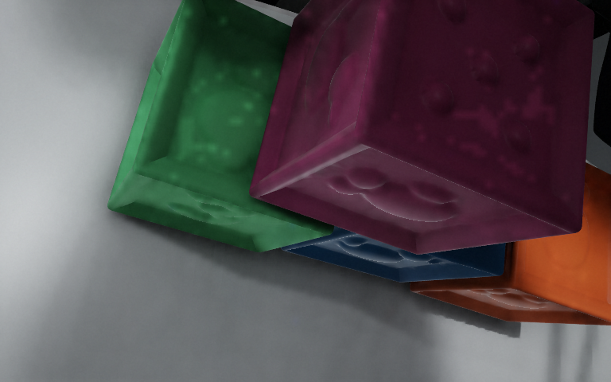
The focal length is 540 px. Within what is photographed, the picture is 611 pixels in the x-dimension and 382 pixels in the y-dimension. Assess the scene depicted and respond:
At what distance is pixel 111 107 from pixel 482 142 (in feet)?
0.41

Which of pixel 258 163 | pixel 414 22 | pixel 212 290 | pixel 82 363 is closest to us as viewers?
pixel 414 22

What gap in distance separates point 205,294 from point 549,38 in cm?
12.6

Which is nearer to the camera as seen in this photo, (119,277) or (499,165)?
(499,165)

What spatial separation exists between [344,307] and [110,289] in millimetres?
83

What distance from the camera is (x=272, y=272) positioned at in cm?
19.1

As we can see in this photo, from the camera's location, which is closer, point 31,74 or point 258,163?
point 258,163

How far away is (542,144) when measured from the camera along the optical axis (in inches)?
4.38

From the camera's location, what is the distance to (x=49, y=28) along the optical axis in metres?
0.17

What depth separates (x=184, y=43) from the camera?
5.32 inches

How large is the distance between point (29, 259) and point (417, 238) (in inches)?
4.42

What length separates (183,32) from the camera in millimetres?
135

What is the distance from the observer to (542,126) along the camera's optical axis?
0.369ft

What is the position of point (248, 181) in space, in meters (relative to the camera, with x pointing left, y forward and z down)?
(0.015, 0.139, -0.002)

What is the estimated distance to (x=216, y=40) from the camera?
0.14 meters

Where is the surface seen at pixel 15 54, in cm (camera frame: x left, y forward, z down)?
(9.0, 16.8, -4.2)

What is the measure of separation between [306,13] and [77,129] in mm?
83

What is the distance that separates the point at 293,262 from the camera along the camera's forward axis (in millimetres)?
195

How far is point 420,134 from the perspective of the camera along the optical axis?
0.316ft

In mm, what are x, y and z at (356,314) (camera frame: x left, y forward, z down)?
(-19, 202, 46)

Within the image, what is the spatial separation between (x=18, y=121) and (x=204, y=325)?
0.282 feet

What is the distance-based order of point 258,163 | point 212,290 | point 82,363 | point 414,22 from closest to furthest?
point 414,22, point 258,163, point 82,363, point 212,290
